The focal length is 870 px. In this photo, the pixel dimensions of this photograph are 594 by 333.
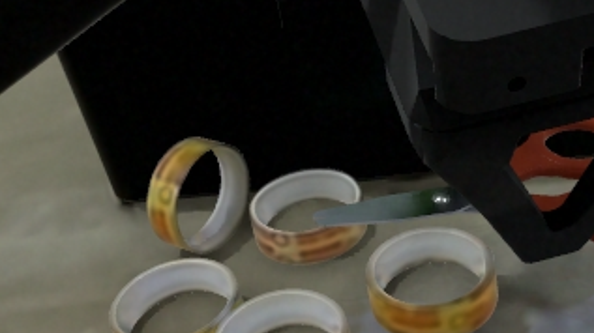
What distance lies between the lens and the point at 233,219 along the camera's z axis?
29.2 centimetres

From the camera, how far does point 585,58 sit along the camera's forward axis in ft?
0.43

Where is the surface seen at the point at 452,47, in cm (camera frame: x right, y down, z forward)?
(1.9, -1.5, 10.7)

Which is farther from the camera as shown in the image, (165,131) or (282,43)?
(165,131)

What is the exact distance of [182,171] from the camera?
265 millimetres

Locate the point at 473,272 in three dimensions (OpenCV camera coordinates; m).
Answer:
(0.051, 0.031, 0.252)

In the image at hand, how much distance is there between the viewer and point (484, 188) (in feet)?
0.51

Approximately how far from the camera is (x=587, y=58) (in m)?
0.13

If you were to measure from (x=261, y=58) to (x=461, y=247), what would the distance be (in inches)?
3.37

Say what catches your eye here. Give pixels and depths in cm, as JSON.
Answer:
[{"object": "tape roll", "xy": [233, 212], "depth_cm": 29.3}]

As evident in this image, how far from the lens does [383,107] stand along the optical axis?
0.28m

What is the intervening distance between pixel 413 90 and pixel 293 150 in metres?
0.16

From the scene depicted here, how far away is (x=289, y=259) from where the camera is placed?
26.9 cm

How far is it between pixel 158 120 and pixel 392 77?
0.530ft

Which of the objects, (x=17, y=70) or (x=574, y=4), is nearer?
(x=574, y=4)

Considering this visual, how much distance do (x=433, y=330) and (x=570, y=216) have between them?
0.186 feet

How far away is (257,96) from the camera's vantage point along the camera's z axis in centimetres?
28.2

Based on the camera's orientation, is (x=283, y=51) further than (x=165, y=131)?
No
